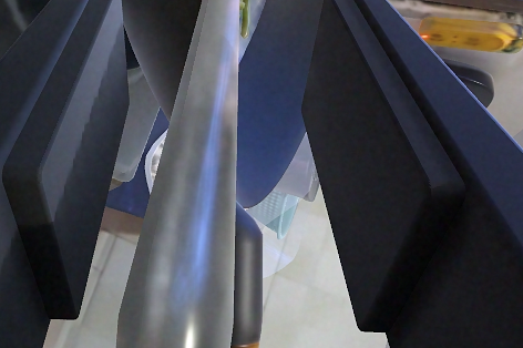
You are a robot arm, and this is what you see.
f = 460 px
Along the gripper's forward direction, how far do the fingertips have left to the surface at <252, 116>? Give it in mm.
222mm
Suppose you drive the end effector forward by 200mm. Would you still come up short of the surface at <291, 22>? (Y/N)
Y
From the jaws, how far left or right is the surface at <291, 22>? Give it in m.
right: 0.075m
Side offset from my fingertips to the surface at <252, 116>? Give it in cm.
right: 3.5cm
